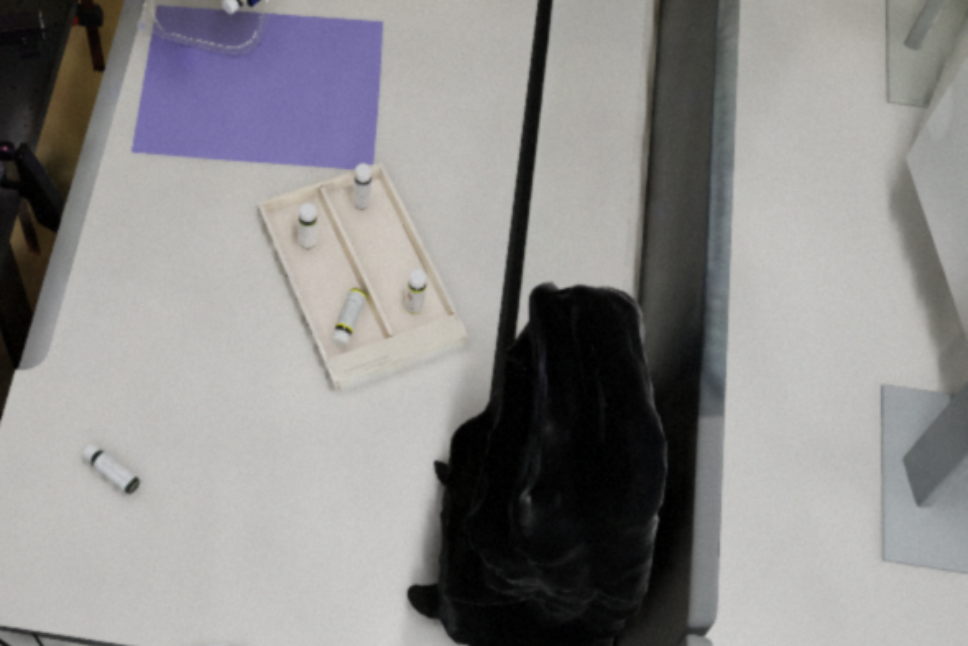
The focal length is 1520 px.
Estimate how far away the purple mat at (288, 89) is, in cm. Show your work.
True span ≈ 33.2 cm
Edge pixels: (143, 78), (379, 96)
Span in pixels = √((379 − 143)² + (96 − 78)²) = 237 px
Distance = focal length × true span / span in pixels = 1520 × 33.2 / 237 = 212.9 cm
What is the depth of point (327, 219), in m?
2.03
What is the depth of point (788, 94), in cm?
214.8
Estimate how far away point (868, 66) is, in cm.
217.4
